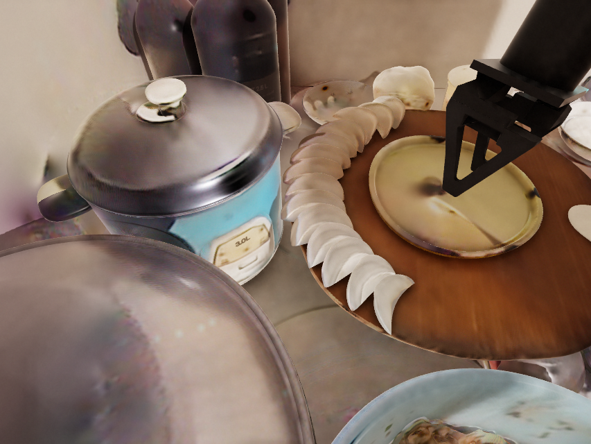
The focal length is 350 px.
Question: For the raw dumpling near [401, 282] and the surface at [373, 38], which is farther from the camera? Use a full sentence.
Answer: Between the raw dumpling near [401, 282] and the surface at [373, 38], the one lying at greater depth is the surface at [373, 38].

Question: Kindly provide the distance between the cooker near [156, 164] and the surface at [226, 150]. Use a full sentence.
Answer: The direct distance between the cooker near [156, 164] and the surface at [226, 150] works out to 0.071 m.

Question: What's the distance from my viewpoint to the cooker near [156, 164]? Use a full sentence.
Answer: Seen from the camera, the cooker near [156, 164] lies at a depth of 0.351 m.

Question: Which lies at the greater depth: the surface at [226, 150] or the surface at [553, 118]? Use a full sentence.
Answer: Comparing how far the surface at [226, 150] and the surface at [553, 118] are from the camera, the farther is the surface at [226, 150].

